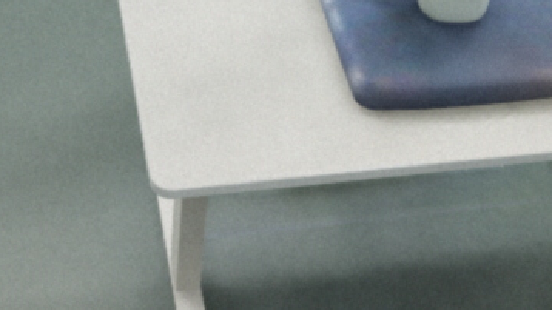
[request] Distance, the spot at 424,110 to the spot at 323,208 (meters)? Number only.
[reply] 0.76
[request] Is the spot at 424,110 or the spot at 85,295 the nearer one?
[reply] spot at 424,110
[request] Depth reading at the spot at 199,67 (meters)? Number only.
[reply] 2.19
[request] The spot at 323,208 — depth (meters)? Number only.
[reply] 2.89
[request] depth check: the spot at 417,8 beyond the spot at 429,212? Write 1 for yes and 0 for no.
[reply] 0
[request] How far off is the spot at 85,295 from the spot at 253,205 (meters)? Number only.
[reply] 0.44
